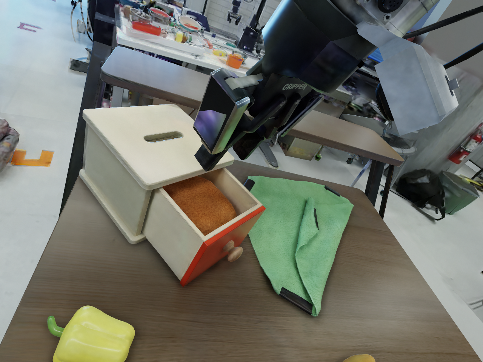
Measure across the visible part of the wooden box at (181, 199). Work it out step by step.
True size ≈ 24.8 cm
Opposite edges: (112, 107), (224, 256)
Size in the image = sqrt((224 - 112)^2 + (256 - 107)^2) = 186 px
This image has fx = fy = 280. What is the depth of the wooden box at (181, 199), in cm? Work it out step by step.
Depth = focal length * true size / size in the image = 280 * 24.8 / 186 = 37.3 cm
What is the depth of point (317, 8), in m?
0.171
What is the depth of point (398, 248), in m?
0.589
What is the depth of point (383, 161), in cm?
61.3
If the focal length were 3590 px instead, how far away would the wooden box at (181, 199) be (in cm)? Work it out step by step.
Depth = focal length * true size / size in the image = 3590 * 24.8 / 186 = 478.7 cm
